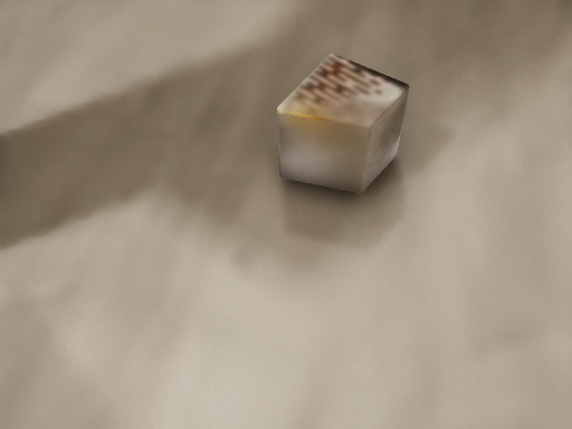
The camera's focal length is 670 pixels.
Q: How far does the point at column 348, row 83 lie from the point of view of this shot?
a) 132 cm b) 25 cm c) 76 cm d) 43 cm
A: b)
Q: What is the depth value of the point at column 280, row 151?
a) 13 cm b) 26 cm c) 54 cm d) 110 cm
A: b)
Q: For this image, determine the depth of the small speckled box at column 340, row 131.
a) 79 cm b) 53 cm c) 36 cm d) 24 cm
A: d)
